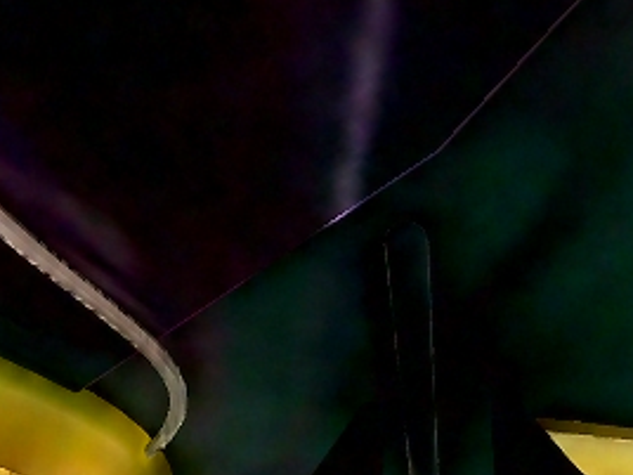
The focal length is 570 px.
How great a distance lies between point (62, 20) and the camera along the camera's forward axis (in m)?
0.078

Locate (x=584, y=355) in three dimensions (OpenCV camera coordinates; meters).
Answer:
(0.055, 0.024, 0.103)

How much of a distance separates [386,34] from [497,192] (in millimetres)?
29

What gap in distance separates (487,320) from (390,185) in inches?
1.35

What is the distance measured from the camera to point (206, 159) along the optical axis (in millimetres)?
86

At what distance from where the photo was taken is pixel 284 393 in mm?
123

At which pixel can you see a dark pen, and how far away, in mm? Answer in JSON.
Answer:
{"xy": [416, 339], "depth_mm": 97}

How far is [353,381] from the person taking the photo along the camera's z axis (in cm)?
11.8

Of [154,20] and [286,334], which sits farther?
[286,334]

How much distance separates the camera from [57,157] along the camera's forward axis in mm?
90

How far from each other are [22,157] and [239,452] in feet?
0.270

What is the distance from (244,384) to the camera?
0.402ft

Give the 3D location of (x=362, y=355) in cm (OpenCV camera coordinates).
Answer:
(1.1, 2.4, 11.2)

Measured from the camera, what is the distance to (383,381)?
0.116 metres

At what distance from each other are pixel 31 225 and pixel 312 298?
0.143 ft

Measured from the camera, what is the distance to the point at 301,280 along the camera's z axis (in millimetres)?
102
